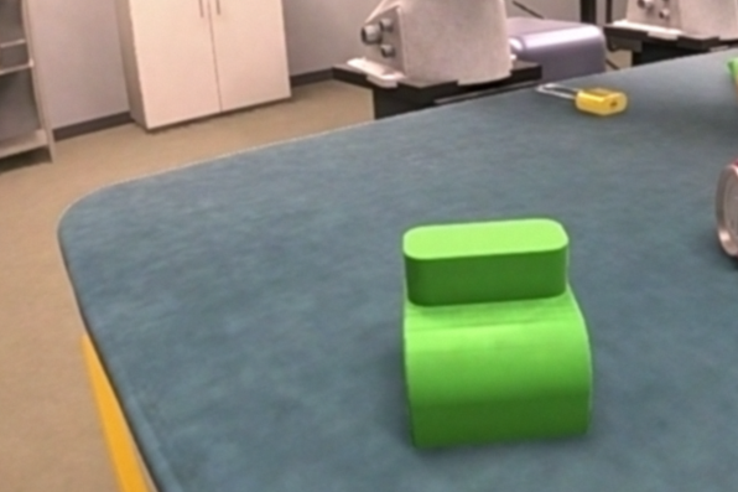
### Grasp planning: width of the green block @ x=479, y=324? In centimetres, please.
Around 6.2 centimetres

